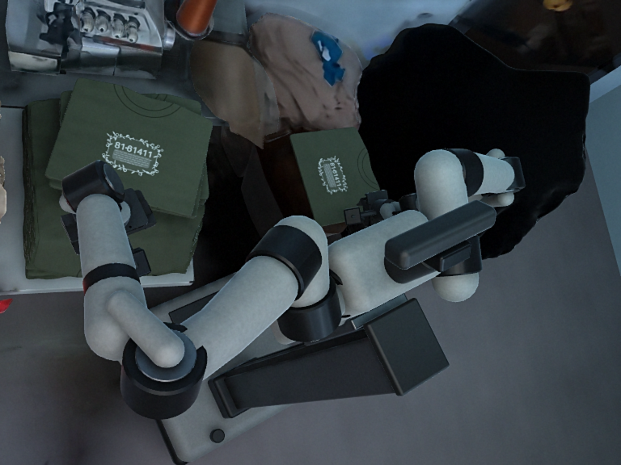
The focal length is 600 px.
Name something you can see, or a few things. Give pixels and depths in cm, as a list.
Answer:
- tan sheet (250, 97): 154.1 cm

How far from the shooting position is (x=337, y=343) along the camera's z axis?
1092 millimetres

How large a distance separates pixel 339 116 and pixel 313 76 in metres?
0.148

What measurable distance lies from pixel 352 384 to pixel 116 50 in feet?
2.887

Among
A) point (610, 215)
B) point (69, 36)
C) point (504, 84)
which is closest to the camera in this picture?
point (69, 36)

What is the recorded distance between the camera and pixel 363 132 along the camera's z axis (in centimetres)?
200.9

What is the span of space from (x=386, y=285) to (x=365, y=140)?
1.171m

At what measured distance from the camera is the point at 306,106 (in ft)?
5.956

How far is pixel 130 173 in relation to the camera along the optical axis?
3.980 feet

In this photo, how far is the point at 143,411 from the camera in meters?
0.635

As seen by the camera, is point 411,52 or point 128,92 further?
point 411,52

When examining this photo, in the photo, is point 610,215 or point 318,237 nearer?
point 318,237

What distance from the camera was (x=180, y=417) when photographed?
70.26 inches

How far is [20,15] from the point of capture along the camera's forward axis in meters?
1.257

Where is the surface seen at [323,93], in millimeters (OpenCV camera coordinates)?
(42, -436, 1872)

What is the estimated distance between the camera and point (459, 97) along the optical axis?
1.879 m

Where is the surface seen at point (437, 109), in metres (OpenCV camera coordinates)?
(0.388, -0.378, 1.837)

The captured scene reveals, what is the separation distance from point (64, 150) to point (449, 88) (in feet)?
3.922
